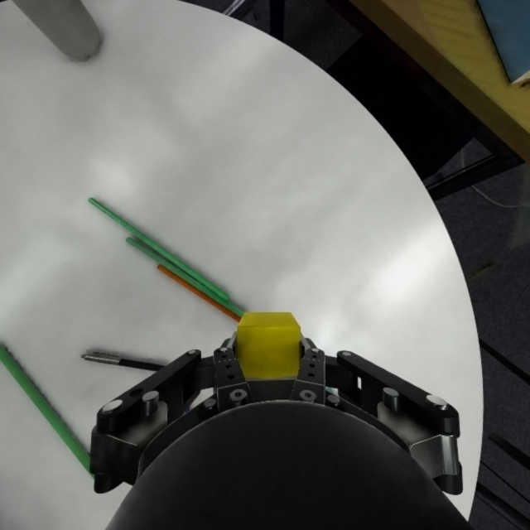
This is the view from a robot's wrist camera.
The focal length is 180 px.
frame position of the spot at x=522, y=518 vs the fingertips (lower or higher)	Lower
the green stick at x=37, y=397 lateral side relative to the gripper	Left
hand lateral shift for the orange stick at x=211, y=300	Left: 7.8 centimeters
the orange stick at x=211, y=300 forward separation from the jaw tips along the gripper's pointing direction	7.9 centimeters
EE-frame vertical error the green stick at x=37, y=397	Down: 11.4 centimeters
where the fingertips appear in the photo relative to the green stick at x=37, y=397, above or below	Above
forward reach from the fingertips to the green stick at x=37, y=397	9.2 centimeters
